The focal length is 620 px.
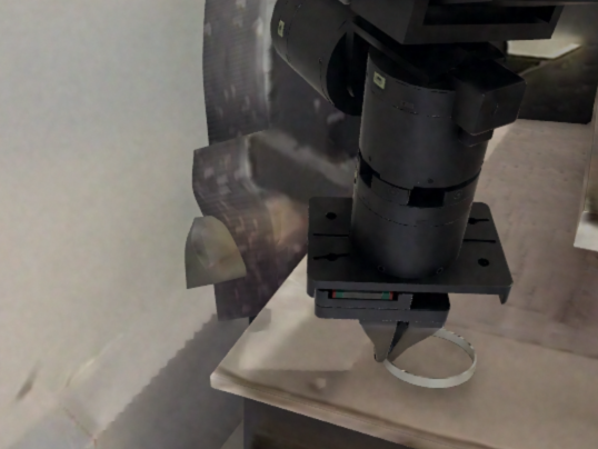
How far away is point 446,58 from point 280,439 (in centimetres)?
29.3

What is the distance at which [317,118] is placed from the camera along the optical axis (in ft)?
2.025

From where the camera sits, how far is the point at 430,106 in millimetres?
234

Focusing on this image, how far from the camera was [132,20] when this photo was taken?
559 millimetres

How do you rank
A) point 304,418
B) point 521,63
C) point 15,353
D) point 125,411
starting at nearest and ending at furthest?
1. point 304,418
2. point 15,353
3. point 125,411
4. point 521,63

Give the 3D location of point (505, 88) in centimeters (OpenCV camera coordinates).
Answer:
(7.5, -5.0, 22.1)

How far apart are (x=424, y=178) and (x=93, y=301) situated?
16.97 inches

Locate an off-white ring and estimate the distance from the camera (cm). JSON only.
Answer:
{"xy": [449, 335], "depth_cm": 40.1}

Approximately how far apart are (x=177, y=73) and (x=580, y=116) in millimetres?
605

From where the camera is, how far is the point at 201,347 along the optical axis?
0.807 metres

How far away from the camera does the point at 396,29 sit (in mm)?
214

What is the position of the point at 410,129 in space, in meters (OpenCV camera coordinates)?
(0.045, -0.038, 0.243)

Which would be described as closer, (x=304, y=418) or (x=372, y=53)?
(x=372, y=53)

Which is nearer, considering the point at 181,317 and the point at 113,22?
the point at 113,22

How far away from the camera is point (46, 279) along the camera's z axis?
535mm

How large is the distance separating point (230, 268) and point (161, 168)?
0.132m

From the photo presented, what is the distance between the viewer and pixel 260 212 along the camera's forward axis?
63.5 cm

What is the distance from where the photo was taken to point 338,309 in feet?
1.010
